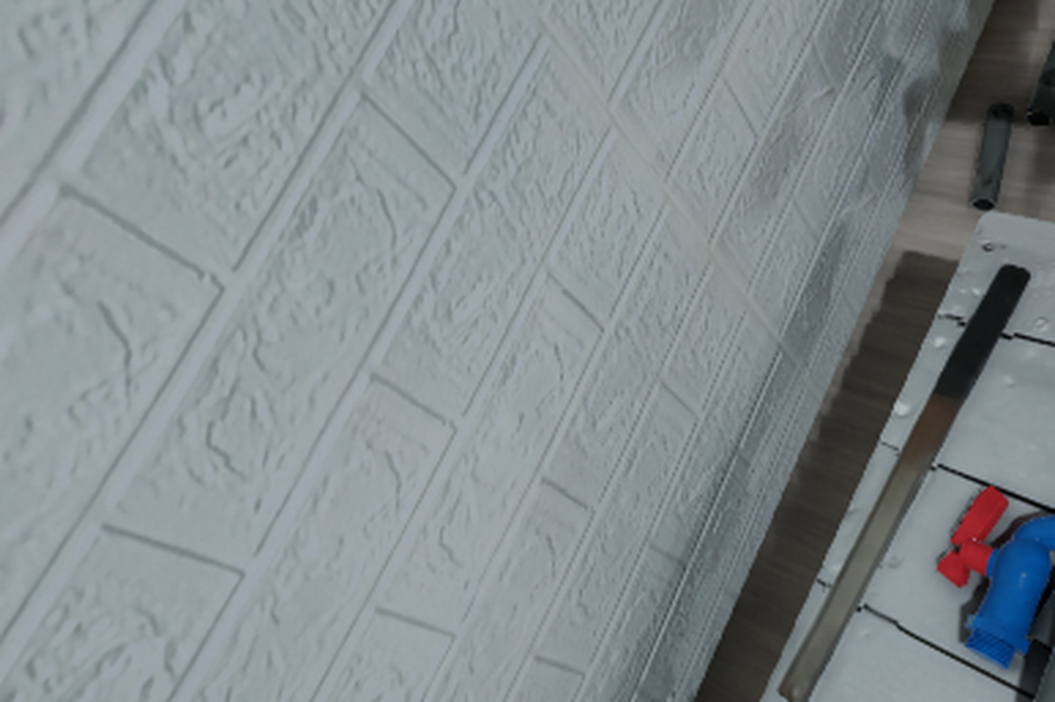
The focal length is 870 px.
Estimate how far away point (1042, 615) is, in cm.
41.4
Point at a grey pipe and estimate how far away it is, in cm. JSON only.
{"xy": [1053, 83], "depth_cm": 82.6}
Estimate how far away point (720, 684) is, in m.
0.73
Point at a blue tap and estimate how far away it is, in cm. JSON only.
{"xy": [1001, 632], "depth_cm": 41.1}
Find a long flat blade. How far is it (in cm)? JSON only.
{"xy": [963, 356], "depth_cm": 50.5}
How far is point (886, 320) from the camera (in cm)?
81.9
